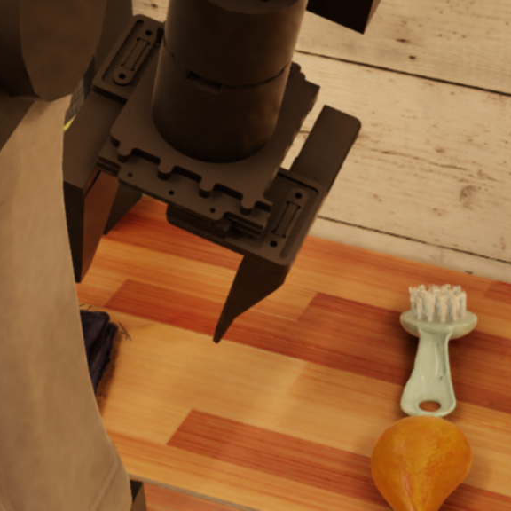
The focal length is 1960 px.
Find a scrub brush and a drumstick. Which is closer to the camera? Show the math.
Scrub brush: pixel (433, 328), depth ≈ 102.2 cm
Drumstick: pixel (422, 444), depth ≈ 92.9 cm
Depths: 92.9 < 102.2
Closer: drumstick
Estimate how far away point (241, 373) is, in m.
1.023
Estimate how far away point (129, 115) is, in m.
0.881
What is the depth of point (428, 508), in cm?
91.2
